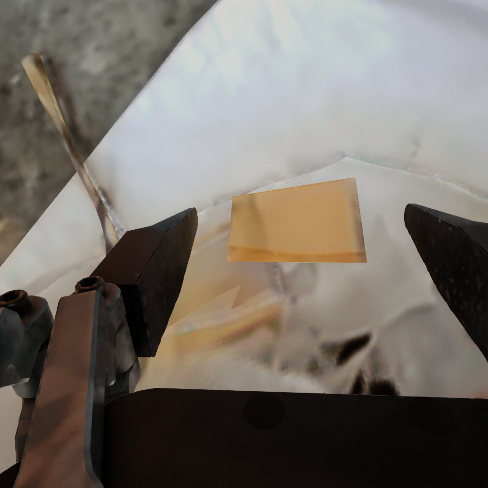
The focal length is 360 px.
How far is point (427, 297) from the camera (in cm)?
12.6
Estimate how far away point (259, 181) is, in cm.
17.8
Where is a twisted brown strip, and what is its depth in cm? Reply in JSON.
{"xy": [35, 75], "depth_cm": 18.0}
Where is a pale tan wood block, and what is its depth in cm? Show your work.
Location: (322, 212)
Endpoints: (230, 220), (361, 220)
Apparent size = 361 - 230 = 131 px
Physical size: about 4.9 cm
Depth = focal length * physical size / apparent size = 360 * 4.9 / 131 = 13.5 cm
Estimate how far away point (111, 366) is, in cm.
5.4
